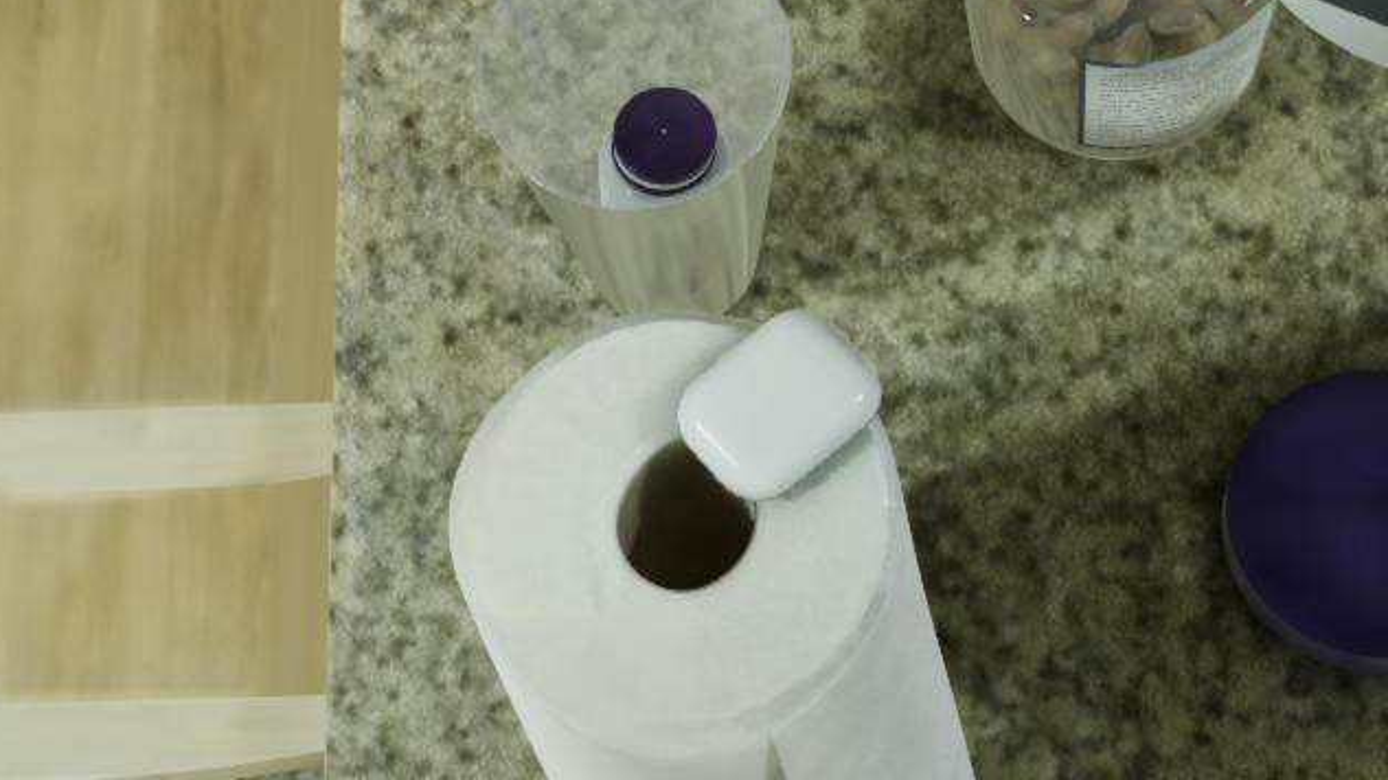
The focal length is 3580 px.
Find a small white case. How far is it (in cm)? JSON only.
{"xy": [757, 434], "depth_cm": 108.4}
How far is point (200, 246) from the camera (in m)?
1.561
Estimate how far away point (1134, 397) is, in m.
1.386
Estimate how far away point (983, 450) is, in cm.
138.4
